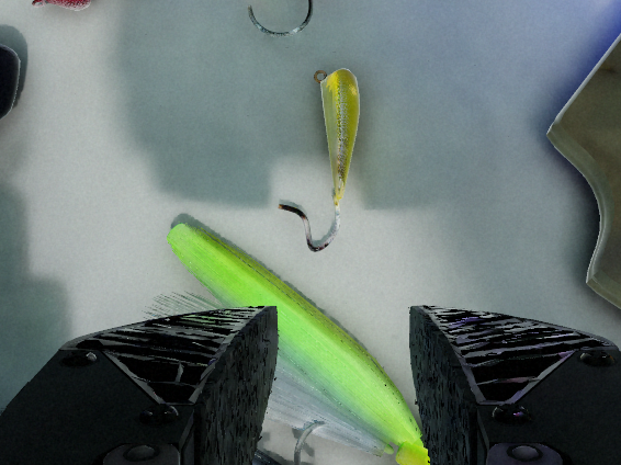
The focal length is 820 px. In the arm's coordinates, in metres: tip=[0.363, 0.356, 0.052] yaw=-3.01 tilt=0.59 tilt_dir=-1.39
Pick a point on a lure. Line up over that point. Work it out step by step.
Lure: pixel (317, 401)
Going straight down, the gripper lands at: (351, 375)
Offset right in the picture: about -0.009 m
Offset up in the picture: about -0.006 m
Picture right, in the arm's axes = (cos(yaw), sin(yaw)) = (cos(-3.01), sin(-3.01)) = (-0.991, -0.131)
Picture up, in the arm's axes = (-sin(yaw), cos(yaw)) = (0.131, -0.991)
Move = offset right * picture right + offset up * picture up = -0.009 * (-0.991, -0.131) + (-0.006) * (0.131, -0.991) = (0.008, 0.007) m
Goal = tip + move = (0.363, 0.356) + (0.008, 0.007) = (0.371, 0.363) m
Length of the move = sqrt(0.008^2 + 0.007^2) = 0.011 m
Lined up before moving (within 0.02 m)? 0.011 < 0.02, so yes
